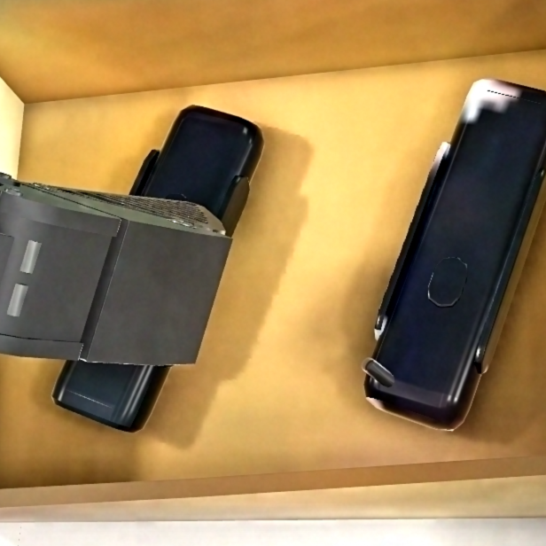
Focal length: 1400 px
The real width of the dark elongated block at column 484, row 252 is roughly 31 mm.
The real-world length of the dark elongated block at column 484, row 252 comes to approximately 94 mm.
From the lens, the dark elongated block at column 484, row 252 is about 361 mm away.
